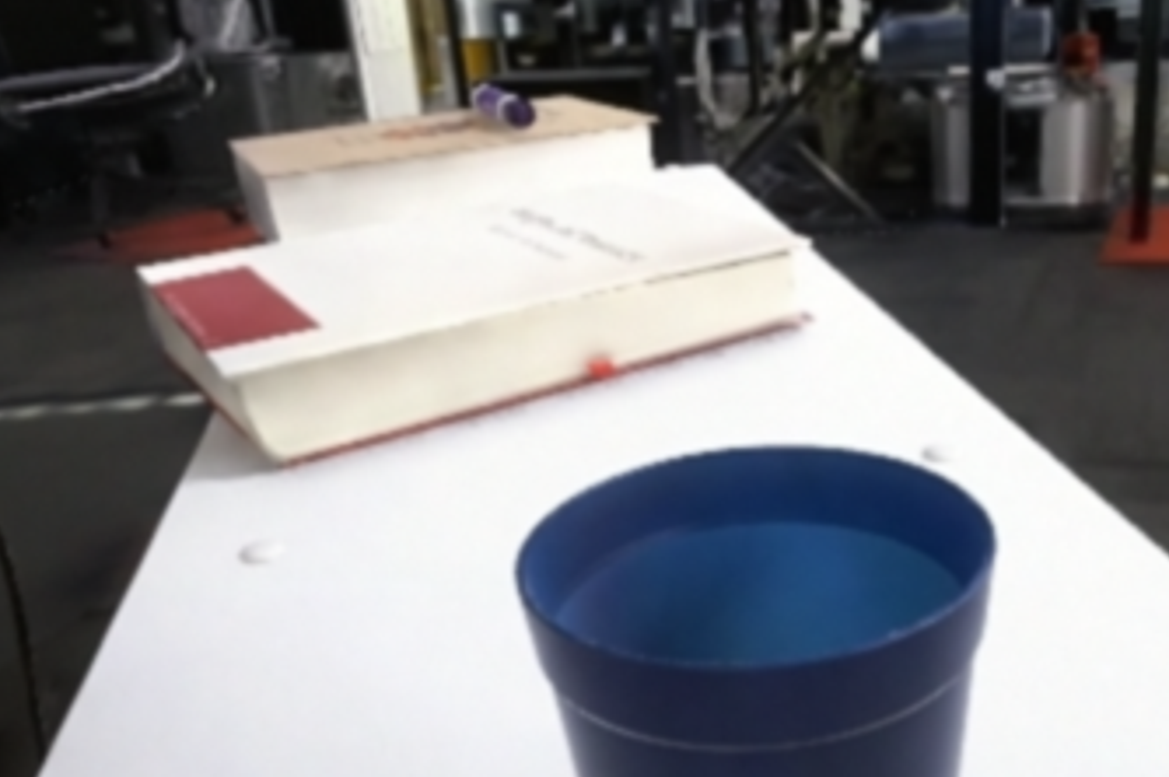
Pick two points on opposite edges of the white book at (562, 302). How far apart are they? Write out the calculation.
True span ~ 26.2 cm
Endpoints: (179, 373), (793, 260)
Span in pixels = sqrt((793 - 179)**2 + (373 - 260)**2) = 624 px
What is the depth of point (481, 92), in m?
0.890
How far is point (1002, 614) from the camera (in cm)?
34.4
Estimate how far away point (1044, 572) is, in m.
0.363
